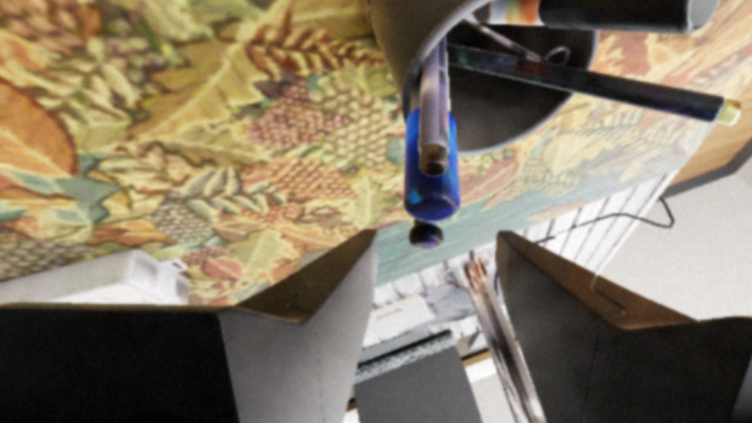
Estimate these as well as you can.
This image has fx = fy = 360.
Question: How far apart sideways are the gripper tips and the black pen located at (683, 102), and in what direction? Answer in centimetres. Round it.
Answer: Just about 9 centimetres right.

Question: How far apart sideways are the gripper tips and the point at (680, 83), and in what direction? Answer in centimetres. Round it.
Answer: Just about 24 centimetres right.

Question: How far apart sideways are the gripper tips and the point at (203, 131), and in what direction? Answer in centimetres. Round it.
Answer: Just about 14 centimetres left.

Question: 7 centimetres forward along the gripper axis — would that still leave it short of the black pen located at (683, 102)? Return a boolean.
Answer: false

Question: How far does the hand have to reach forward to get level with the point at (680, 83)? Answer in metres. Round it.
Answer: About 0.24 metres, forward only.

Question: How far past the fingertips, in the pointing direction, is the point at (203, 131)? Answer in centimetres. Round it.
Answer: It's 11 centimetres.

